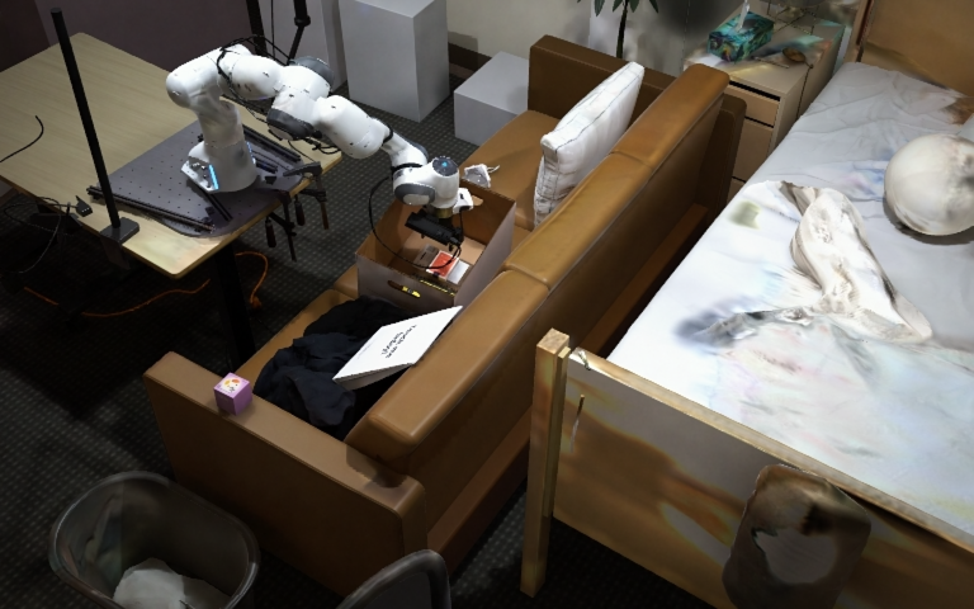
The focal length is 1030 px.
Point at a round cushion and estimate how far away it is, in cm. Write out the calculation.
Pixel: (923, 168)
Endpoints: (928, 134), (928, 234)
Span in the image = 234 - 134 = 100 px
Physical span ~ 28.5 cm
Depth = focal length * physical span / span in the image = 1030 * 28.5 / 100 = 293.6 cm
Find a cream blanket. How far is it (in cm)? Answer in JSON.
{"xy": [874, 311], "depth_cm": 268.6}
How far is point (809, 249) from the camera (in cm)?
282.9
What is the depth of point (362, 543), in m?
2.476
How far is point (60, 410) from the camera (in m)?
3.400
